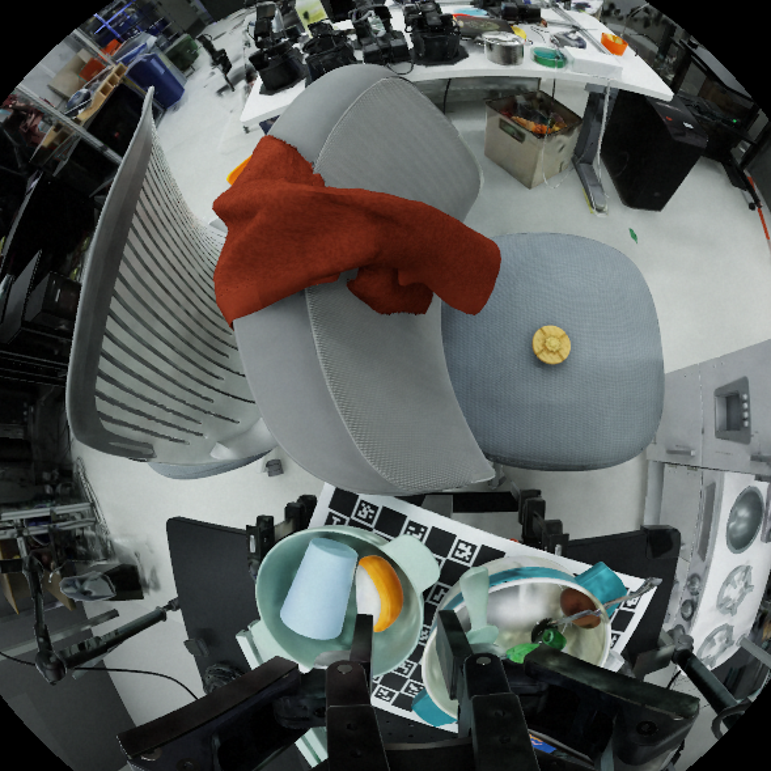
Are the gripper and the light blue cup at x=317, y=609 aligned to within 0.04 meters? Write 1 for yes and 0 for no.
Answer: 0
Are the gripper and the spot at x=282, y=597 aligned to within 0.05 meters? Write 1 for yes and 0 for no.
Answer: 0
gripper to the red towel at x=320, y=242: go left or go right?
Answer: Left.
The gripper should point straight at the spot at x=238, y=343. How far must it move in each in-plane direction?
Answer: Left 0.097 meters / up 0.143 meters.
Vertically, in the tool's frame, how far is it from the tool tip's line to the red towel at x=320, y=242?
Answer: Up 0.200 meters.
Are you pointing at the spot at x=330, y=537 closely enough that the miss is under 0.028 meters? Write 1 for yes and 0 for no.
Answer: 0
How far forward along the tool axis does the light blue cup at x=317, y=609 sit relative to the gripper's fingertips?
Answer: Approx. 0.076 meters.
In the approach direction, what's the distance between the fingertips and the red towel at x=320, y=242?
Answer: Approx. 0.033 meters.
